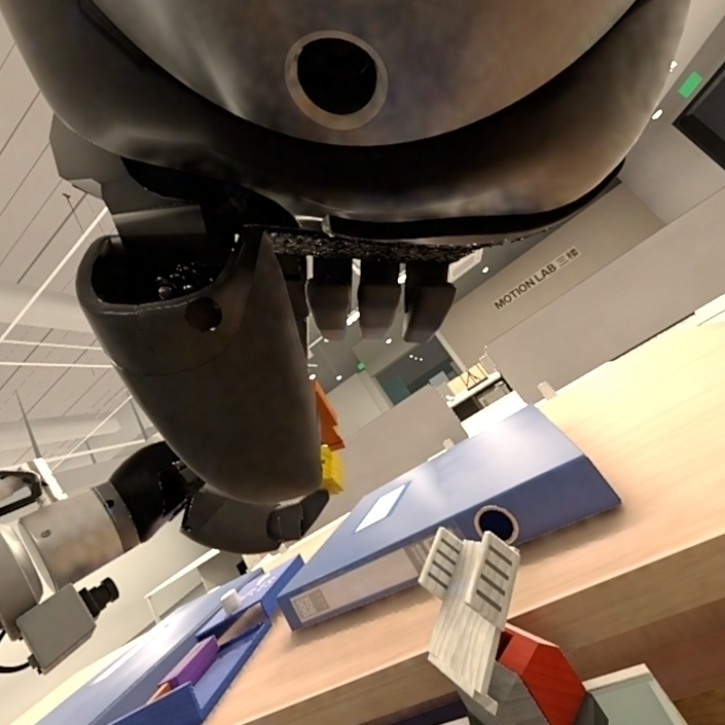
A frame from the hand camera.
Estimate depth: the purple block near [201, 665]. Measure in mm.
303 millimetres, roughly.

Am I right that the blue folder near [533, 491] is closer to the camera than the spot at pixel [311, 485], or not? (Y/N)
N

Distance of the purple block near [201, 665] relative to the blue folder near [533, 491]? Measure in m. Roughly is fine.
Best guess: 0.40 metres.

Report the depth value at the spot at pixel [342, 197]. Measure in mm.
It's about 27 millimetres away.

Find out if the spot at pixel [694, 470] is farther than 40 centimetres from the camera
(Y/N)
N

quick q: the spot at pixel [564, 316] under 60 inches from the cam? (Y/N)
Y

